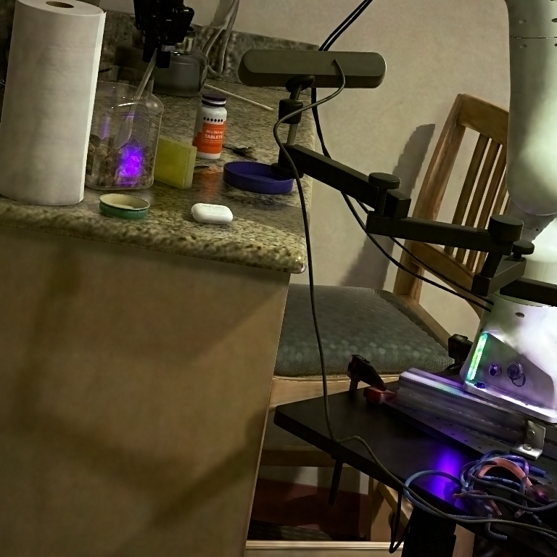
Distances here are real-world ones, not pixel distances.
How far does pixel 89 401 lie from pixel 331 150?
1232 millimetres

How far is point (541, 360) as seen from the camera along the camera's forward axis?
8.388ft

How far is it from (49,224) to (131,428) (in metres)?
0.342

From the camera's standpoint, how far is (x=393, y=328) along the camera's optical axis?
11.000ft

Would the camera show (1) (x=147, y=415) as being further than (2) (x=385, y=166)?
No

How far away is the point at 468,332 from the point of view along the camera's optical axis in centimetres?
383.4

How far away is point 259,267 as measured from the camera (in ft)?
8.380

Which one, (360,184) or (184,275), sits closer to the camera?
(360,184)

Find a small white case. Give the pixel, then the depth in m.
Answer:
(201,209), 2.611 m

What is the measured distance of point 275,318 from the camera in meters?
2.602

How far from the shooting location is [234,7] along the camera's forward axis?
3.611 m

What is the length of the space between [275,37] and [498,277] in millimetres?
1734

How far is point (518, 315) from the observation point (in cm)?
258.3

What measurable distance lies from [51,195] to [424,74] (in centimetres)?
130.7

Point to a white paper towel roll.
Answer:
(67, 67)

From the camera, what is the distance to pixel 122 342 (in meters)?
2.621

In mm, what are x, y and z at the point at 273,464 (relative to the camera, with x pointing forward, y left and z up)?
(3742, 10, -391)

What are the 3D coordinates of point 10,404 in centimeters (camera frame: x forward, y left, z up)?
(265.5, 40.0, -18.8)

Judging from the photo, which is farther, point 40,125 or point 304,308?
point 304,308
